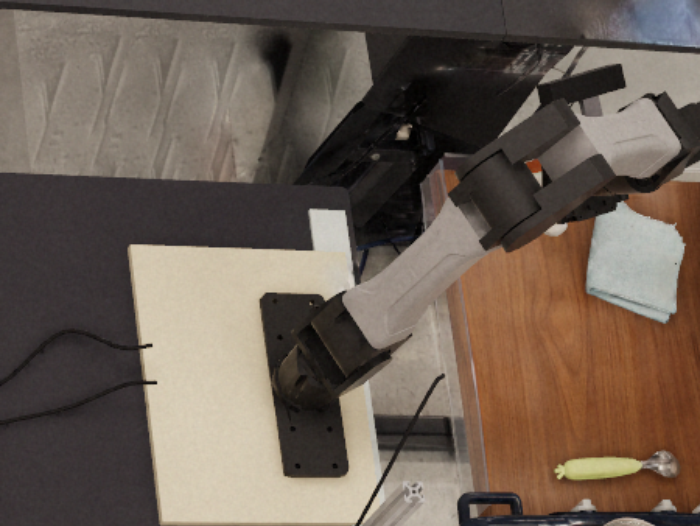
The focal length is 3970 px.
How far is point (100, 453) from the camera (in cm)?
391.6
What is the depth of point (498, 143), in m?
3.728
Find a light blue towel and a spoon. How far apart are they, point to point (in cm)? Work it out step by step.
Light blue towel: pixel (627, 263), depth: about 421.1 cm
Spoon: pixel (590, 466), depth: about 409.7 cm
Difference across the image: about 21.9 cm
Depth difference = 421.1 - 409.7 = 11.4 cm
Distance = sqrt(difference across the image^2 + depth difference^2) = sqrt(21.9^2 + 11.4^2) = 24.7 cm
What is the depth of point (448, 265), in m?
3.794
